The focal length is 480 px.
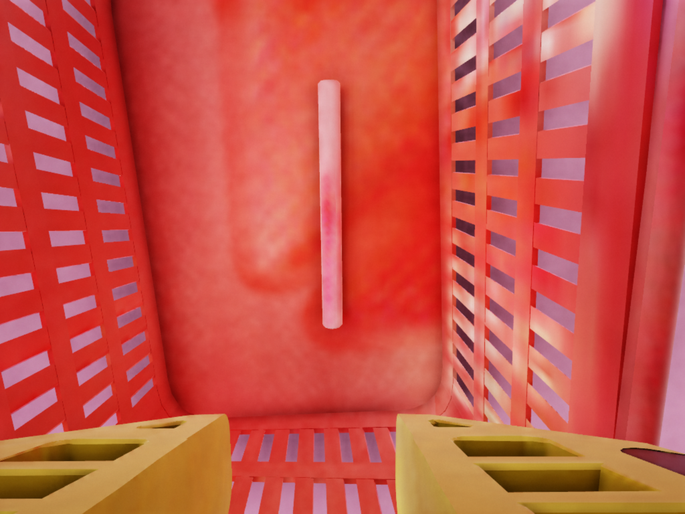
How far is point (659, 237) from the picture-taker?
0.242 feet

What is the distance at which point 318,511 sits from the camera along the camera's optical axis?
194 millimetres

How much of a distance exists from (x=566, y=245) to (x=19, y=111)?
0.401ft

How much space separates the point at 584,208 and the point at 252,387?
13.6 cm

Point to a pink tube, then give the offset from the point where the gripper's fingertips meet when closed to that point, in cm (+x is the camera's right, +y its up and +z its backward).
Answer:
[334,188], offset (0.2, 5.1, -7.9)

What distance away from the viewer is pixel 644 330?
0.077m

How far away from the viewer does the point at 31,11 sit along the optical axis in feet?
0.522

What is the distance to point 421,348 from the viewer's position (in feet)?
0.579

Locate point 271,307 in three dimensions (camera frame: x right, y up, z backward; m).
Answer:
(-0.026, -0.018, -0.175)

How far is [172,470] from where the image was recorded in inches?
1.93

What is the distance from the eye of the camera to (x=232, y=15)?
0.504 feet

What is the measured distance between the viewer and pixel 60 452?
0.053 metres

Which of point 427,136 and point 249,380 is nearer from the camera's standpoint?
point 427,136

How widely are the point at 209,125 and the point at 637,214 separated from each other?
131 millimetres

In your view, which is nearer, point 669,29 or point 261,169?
point 669,29

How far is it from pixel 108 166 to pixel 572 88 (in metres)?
0.129

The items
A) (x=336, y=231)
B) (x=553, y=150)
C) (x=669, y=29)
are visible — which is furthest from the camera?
(x=336, y=231)

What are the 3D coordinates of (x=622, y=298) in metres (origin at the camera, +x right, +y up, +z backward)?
(0.046, -0.007, -0.080)
